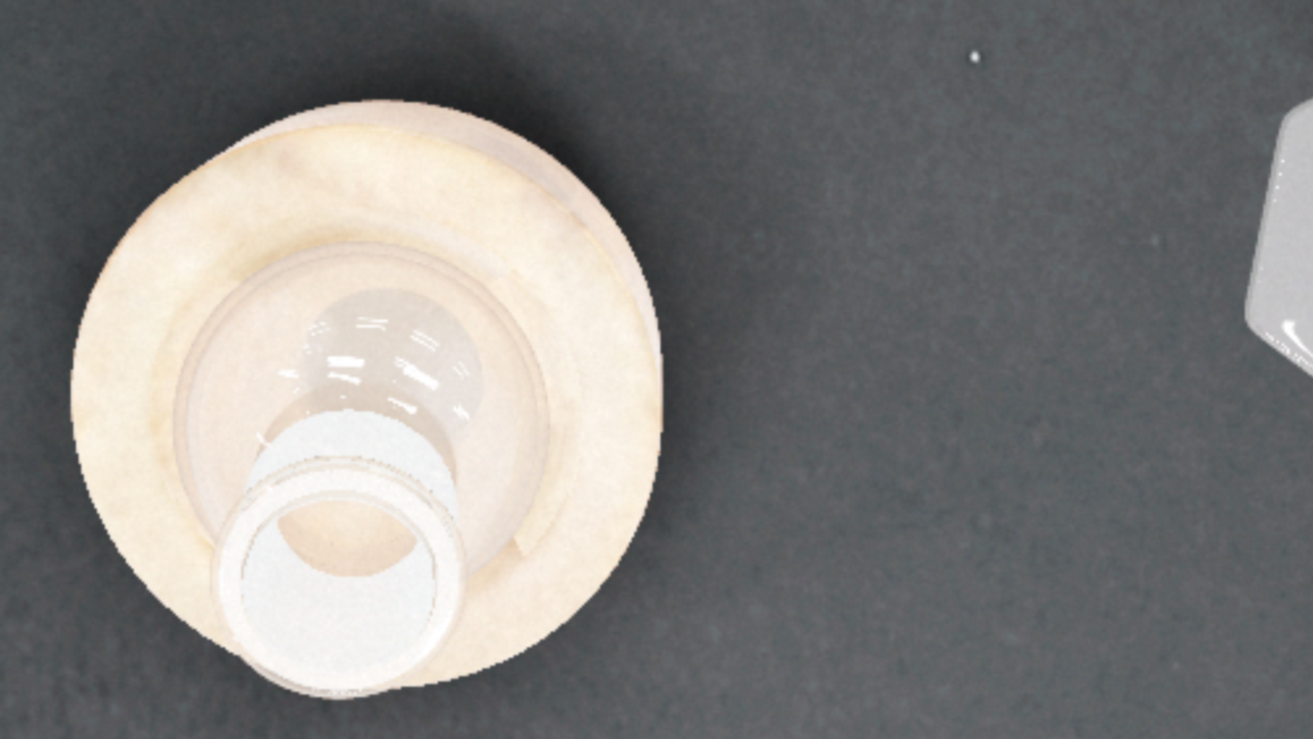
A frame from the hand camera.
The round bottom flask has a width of 5 centimeters.
